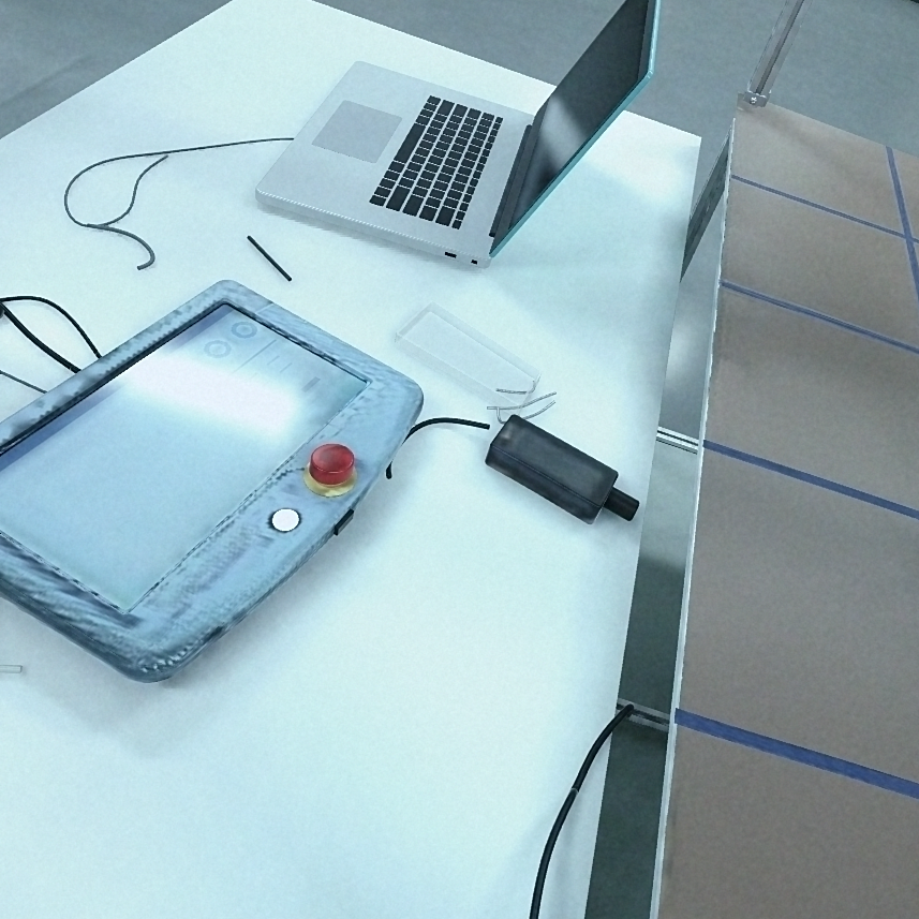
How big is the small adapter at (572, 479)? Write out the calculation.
Actual size ~ 13.5 cm
Edge pixels: (496, 435), (633, 516)
Size in the image = sqrt((633 - 496)**2 + (516 - 435)**2) = 159 px
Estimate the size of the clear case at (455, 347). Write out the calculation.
Actual size ~ 14.3 cm
Edge pixels: (408, 319), (531, 393)
Size in the image = sqrt((531 - 408)**2 + (393 - 319)**2) = 144 px
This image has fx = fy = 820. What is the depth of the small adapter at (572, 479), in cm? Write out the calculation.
Depth = focal length * actual size / size in the image = 820 * 13.5 / 159 = 69.6 cm
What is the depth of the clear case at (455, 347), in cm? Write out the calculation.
Depth = focal length * actual size / size in the image = 820 * 14.3 / 144 = 81.4 cm
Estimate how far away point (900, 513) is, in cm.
68.3
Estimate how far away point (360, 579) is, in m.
0.60
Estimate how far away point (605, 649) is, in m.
0.62
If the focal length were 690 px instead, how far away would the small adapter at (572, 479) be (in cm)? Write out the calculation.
Depth = focal length * actual size / size in the image = 690 * 13.5 / 159 = 58.6 cm
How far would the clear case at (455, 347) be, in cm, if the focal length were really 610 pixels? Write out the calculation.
Depth = focal length * actual size / size in the image = 610 * 14.3 / 144 = 60.6 cm
